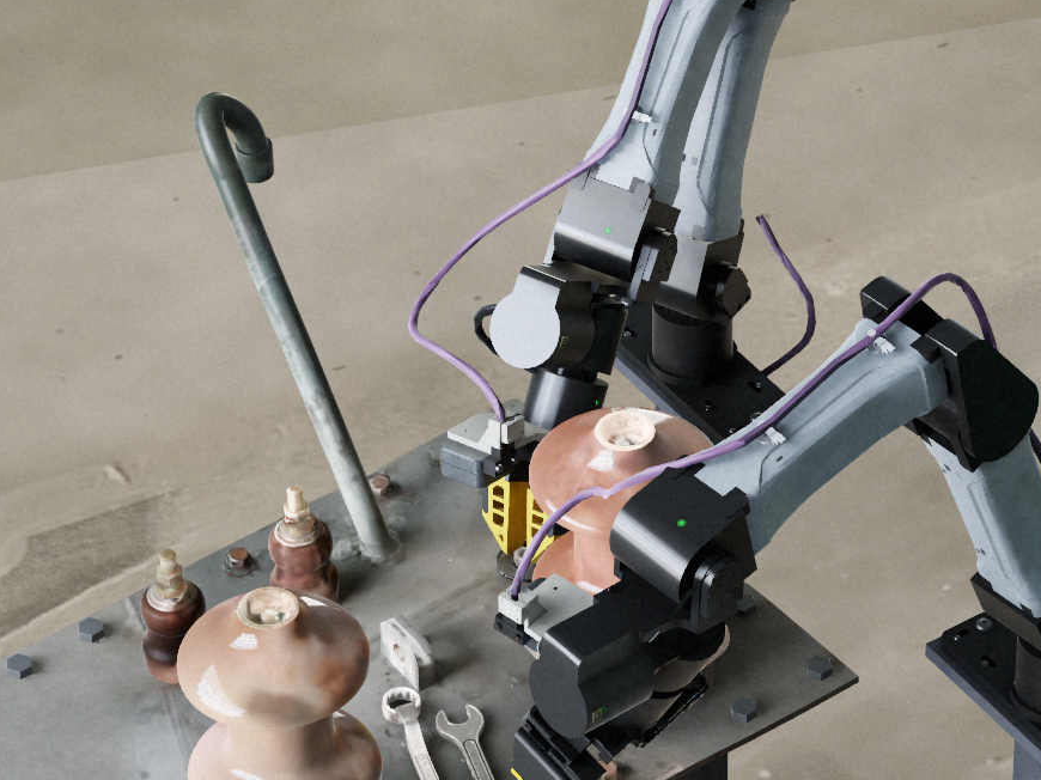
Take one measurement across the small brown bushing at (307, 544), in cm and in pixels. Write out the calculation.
Physical size ≈ 4.7 cm
Endpoints: (268, 547), (332, 543)
Size in pixels = √((332 - 268)² + (547 - 543)²) = 64 px
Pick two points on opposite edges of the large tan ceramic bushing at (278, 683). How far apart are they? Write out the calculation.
Physical size ≈ 12.4 cm
Endpoints: (179, 683), (363, 683)
Size in pixels = 363 - 179 = 184 px
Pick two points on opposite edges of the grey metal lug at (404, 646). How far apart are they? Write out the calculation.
Physical size ≈ 5.8 cm
Endpoints: (381, 622), (435, 679)
Size in pixels = √((435 - 381)² + (679 - 622)²) = 79 px
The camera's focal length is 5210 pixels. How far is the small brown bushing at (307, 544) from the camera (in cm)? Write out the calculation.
Distance = focal length · physical size / size in pixels = 5210 · 4.7 / 64 = 382.6 cm
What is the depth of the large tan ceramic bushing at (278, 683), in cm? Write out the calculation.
Distance = focal length · physical size / size in pixels = 5210 · 12.4 / 184 = 351.1 cm
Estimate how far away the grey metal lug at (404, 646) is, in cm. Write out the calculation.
Distance = focal length · physical size / size in pixels = 5210 · 5.8 / 79 = 382.5 cm
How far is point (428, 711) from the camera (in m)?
3.762
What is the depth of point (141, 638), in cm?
383.1
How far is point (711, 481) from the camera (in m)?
3.326
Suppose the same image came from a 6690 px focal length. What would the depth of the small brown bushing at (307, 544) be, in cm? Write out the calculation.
Distance = focal length · physical size / size in pixels = 6690 · 4.7 / 64 = 491.3 cm
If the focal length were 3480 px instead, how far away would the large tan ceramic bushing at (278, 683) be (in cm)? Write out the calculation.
Distance = focal length · physical size / size in pixels = 3480 · 12.4 / 184 = 234.5 cm
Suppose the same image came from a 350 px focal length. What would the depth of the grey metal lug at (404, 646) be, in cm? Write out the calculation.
Distance = focal length · physical size / size in pixels = 350 · 5.8 / 79 = 25.7 cm
